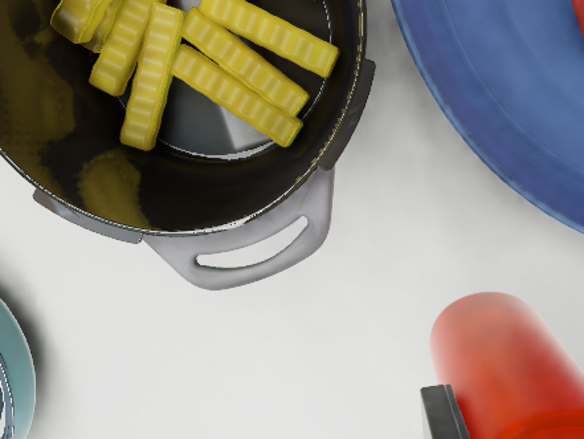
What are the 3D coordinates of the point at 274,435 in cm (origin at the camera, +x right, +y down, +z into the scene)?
(-0.7, 9.2, 30.9)

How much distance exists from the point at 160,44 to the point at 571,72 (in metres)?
0.149

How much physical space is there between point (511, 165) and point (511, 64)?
4.0cm

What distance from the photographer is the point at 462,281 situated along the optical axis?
0.949 feet

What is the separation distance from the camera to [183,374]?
0.308 metres

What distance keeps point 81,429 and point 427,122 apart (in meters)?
0.194

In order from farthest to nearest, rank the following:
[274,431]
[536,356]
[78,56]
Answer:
[274,431], [78,56], [536,356]

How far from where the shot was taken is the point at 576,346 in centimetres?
28.9

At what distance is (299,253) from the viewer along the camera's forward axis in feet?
0.709

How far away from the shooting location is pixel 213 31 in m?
0.268

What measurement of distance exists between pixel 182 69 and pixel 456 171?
10.9 centimetres

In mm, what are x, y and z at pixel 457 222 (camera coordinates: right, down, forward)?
(66, 1, 285)

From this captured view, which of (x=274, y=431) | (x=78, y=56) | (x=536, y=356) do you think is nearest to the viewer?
(x=536, y=356)

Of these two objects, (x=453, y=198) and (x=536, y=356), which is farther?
(x=453, y=198)

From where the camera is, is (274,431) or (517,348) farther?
(274,431)

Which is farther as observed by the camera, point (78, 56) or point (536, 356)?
point (78, 56)

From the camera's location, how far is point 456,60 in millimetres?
261

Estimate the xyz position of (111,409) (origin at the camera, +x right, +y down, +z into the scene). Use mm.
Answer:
(-76, 81, 314)

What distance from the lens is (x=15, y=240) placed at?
30.5 centimetres

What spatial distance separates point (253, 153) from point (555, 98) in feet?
0.379

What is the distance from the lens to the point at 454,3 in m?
0.262

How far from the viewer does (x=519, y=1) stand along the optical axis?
26.3 centimetres

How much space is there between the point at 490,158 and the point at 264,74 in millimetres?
87
